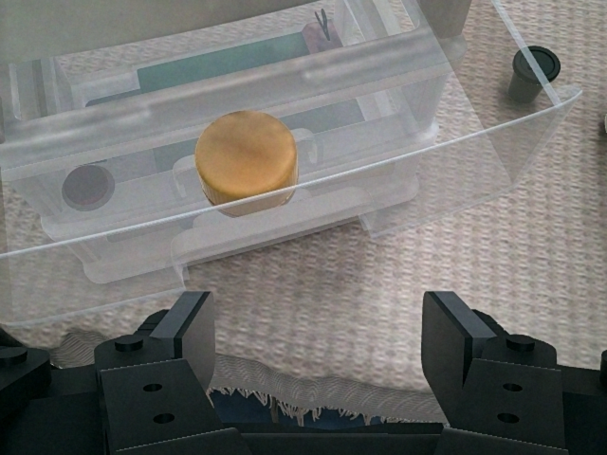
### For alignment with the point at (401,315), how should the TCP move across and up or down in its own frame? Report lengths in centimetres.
right 5.4 cm and down 5.6 cm

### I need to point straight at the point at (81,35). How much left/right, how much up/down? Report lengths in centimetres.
left 7.4 cm and up 8.0 cm

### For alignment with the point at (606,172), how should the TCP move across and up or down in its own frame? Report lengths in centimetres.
right 19.6 cm and up 2.3 cm

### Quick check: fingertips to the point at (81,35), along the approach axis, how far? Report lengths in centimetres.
5.2 cm

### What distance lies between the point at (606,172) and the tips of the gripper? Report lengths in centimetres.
31.3 cm

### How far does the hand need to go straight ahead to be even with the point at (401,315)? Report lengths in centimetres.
18.7 cm

